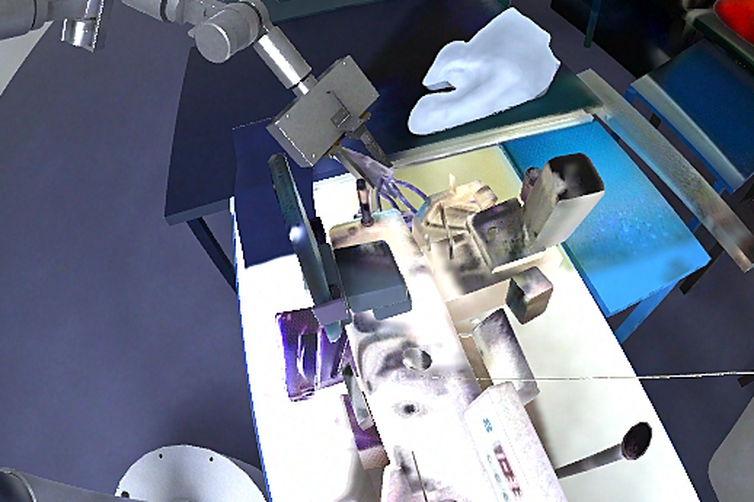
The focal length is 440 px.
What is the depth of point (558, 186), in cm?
40.9
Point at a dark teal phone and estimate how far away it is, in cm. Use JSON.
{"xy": [310, 267], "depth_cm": 27.4}
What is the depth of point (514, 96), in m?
1.033
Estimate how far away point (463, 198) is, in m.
0.495
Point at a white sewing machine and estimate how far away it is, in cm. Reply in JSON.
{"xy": [460, 445], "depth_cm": 33.9}
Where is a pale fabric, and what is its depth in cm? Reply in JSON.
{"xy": [517, 50], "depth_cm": 103.5}
